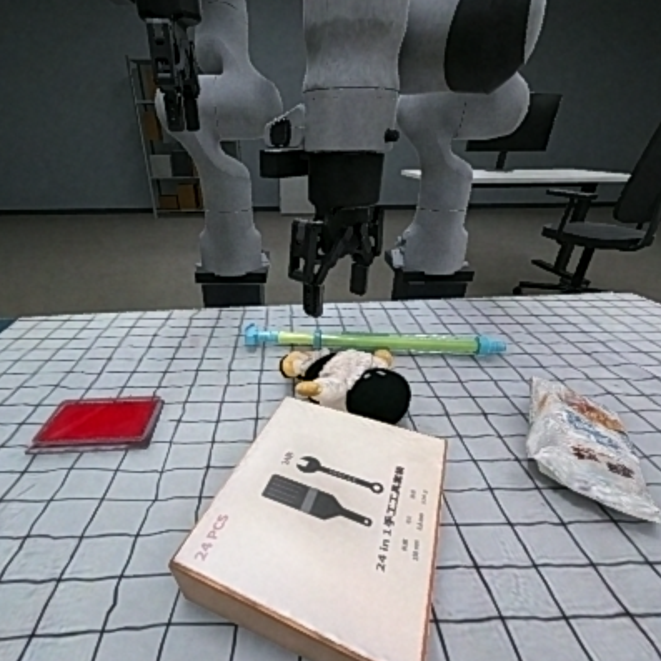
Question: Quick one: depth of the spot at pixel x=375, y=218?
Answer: 45.6 centimetres

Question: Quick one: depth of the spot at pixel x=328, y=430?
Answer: 35.7 centimetres

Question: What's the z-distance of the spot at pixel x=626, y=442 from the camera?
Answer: 41.4 centimetres

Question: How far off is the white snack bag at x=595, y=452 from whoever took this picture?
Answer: 38.7 centimetres

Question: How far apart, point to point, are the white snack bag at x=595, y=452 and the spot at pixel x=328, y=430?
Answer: 26.5 centimetres

